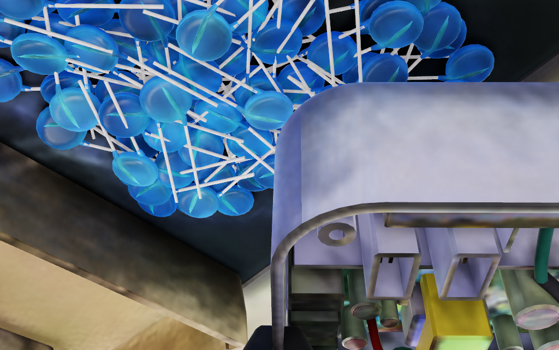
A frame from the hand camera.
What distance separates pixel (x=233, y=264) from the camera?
Approximately 0.231 meters.
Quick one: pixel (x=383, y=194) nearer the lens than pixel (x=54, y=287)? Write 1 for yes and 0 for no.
1
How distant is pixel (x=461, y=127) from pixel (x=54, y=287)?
Approximately 0.186 meters.
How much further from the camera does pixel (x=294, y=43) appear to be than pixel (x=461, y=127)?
Approximately 0.067 meters.
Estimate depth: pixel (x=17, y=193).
Approximately 0.168 meters.
